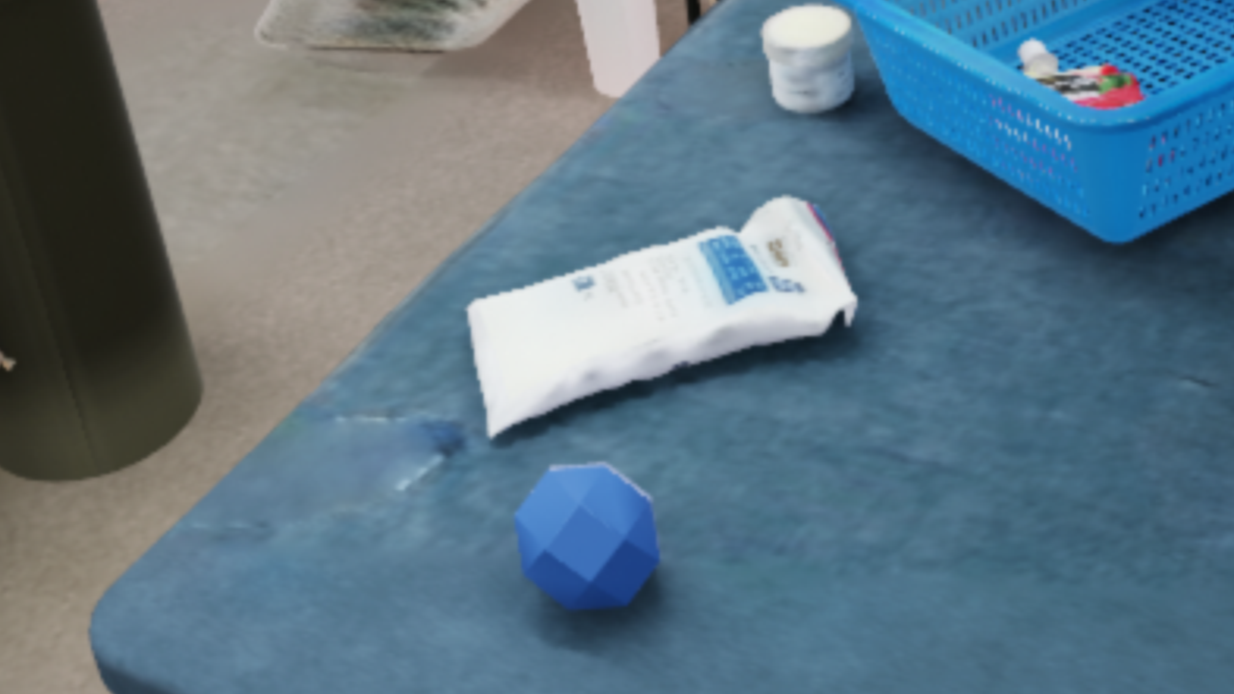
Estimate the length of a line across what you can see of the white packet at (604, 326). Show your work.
Actual size ≈ 20.1 cm
Edges: (477, 366), (838, 254)
Size in pixels = √((838 - 477)² + (366 - 254)²) = 378 px
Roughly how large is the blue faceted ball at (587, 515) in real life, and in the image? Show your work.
Actual size ≈ 6.5 cm
Edges: (587, 464), (587, 608)
Size in pixels = 608 - 464 = 144 px
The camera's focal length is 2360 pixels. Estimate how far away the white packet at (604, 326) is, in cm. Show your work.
Depth = focal length · actual size / size in pixels = 2360 · 20.1 / 378 = 125.5 cm
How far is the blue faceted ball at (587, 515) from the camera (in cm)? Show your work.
Depth = focal length · actual size / size in pixels = 2360 · 6.5 / 144 = 106.5 cm
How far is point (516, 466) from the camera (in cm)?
120.6
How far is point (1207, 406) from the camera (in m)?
1.138
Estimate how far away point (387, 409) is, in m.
1.269
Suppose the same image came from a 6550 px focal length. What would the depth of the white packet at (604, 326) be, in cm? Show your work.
Depth = focal length · actual size / size in pixels = 6550 · 20.1 / 378 = 348.3 cm
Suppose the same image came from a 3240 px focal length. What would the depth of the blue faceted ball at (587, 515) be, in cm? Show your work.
Depth = focal length · actual size / size in pixels = 3240 · 6.5 / 144 = 146.2 cm
